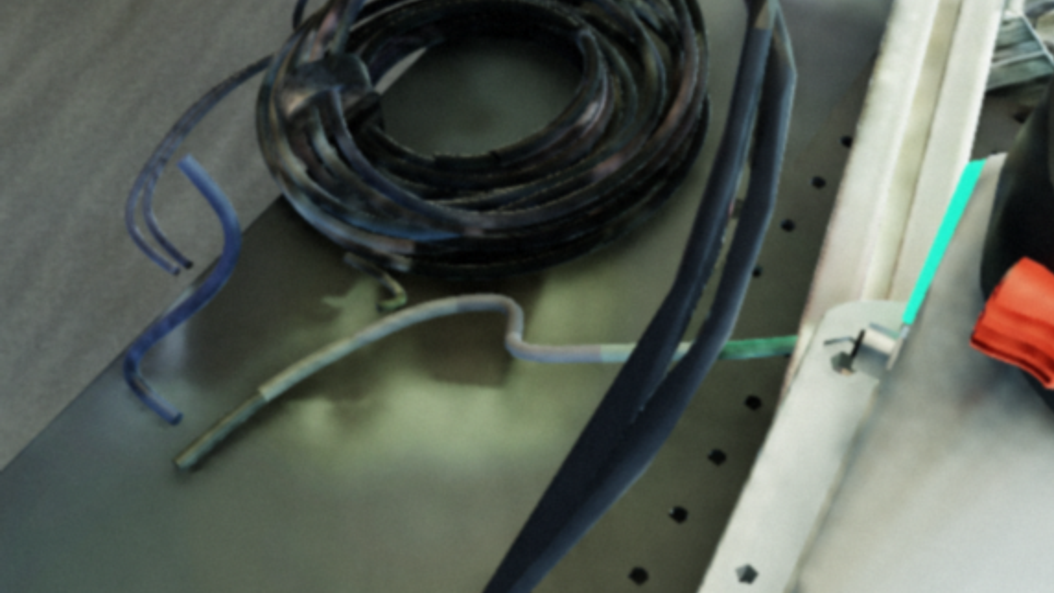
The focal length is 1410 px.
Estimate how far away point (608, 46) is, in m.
0.548
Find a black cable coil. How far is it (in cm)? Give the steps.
Pixel: (332, 102)
Opposite edges: (256, 125), (709, 125)
Size in pixels = 709 - 256 = 453 px
Physical size ≈ 16.7 cm
Distance = focal length · physical size / size in pixels = 1410 · 16.7 / 453 = 52.0 cm
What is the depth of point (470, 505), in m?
0.458
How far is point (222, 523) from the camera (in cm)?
44.9
